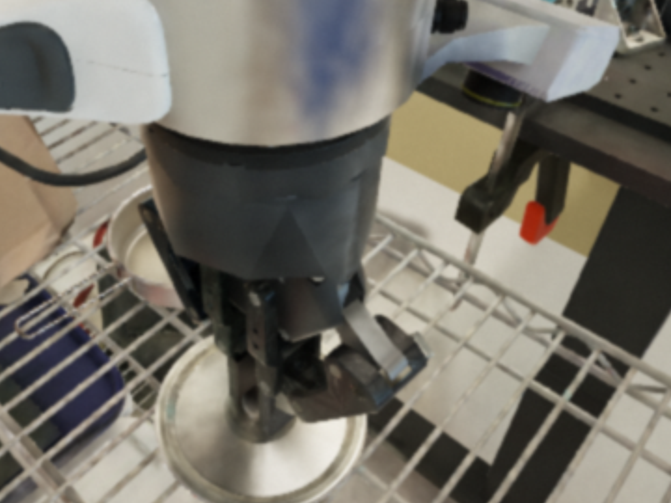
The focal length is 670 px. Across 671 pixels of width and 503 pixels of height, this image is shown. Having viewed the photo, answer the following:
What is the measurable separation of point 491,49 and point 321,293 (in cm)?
8.8

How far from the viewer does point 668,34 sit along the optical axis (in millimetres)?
552

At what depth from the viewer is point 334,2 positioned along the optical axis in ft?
0.438

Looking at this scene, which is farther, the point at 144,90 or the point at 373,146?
the point at 373,146

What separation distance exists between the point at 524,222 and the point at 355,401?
0.456 m

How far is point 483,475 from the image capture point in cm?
101.4

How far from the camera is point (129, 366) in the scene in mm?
1080

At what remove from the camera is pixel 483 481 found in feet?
3.308

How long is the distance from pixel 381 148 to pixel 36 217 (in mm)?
300

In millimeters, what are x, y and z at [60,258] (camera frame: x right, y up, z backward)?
(-582, -14, -1354)

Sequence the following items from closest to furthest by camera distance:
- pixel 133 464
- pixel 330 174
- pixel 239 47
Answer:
pixel 239 47
pixel 330 174
pixel 133 464

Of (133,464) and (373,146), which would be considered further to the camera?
(133,464)

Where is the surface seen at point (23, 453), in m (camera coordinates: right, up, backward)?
(-0.173, -0.111, -0.357)

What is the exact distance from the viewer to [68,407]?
77.5cm

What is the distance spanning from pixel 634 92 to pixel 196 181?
42.1cm

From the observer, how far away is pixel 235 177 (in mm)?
170

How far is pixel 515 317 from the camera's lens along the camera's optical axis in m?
0.436

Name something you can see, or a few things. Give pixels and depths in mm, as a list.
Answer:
- metal bowl [123,228]: 427 mm
